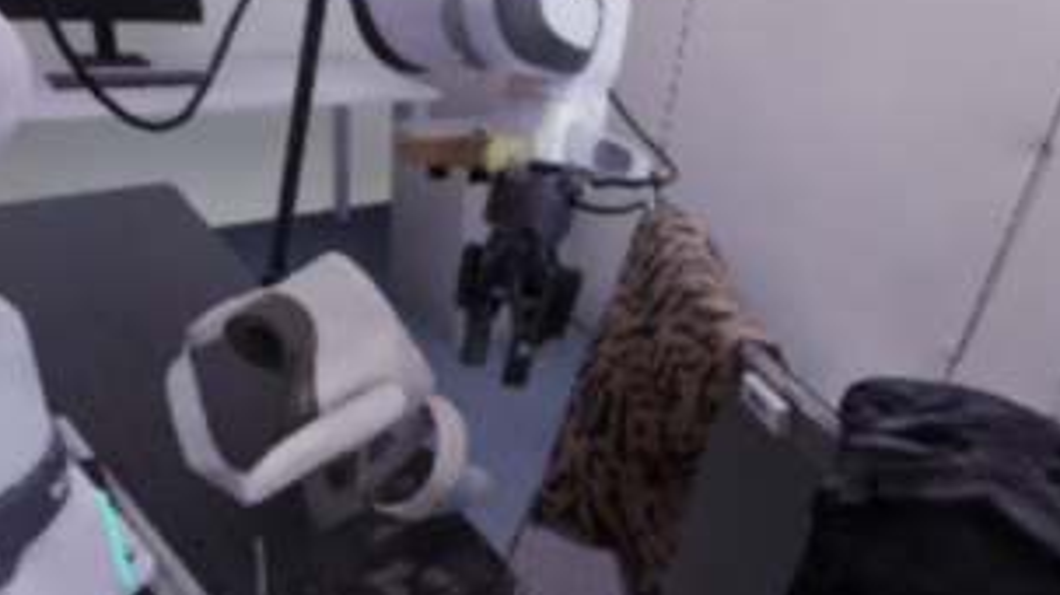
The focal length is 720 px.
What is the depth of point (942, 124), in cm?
158.7
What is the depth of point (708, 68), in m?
2.023
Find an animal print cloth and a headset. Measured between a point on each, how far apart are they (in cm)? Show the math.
Animal print cloth: pixel (638, 498), depth ≈ 42.3 cm
Headset: pixel (334, 400), depth ≈ 47.4 cm
Gap across the image ≈ 20.1 cm
Depth gap = 47.4 - 42.3 = 5.1 cm
Total distance = √(gap across the image² + depth gap²) = √(20.1² + 5.1²) = 20.7 cm
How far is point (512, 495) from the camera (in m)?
1.848
